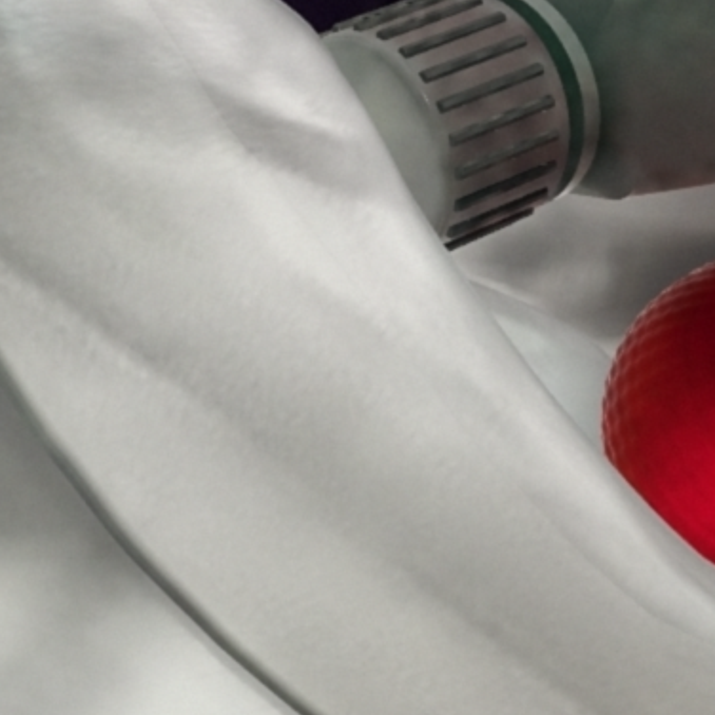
| distance from camera to the spot at pixel (463, 105) | 43 centimetres |
| the spot at pixel (474, 78) depth value | 43 centimetres |
| distance between the spot at pixel (552, 151) and the spot at pixel (630, 8) | 2 centimetres |
| the spot at pixel (617, 97) to the spot at pixel (474, 78) straight line | 2 centimetres |
| the spot at pixel (630, 8) observed depth | 44 centimetres |
| the spot at pixel (617, 97) camera depth | 45 centimetres |
| the spot at pixel (552, 151) camera distance | 44 centimetres |
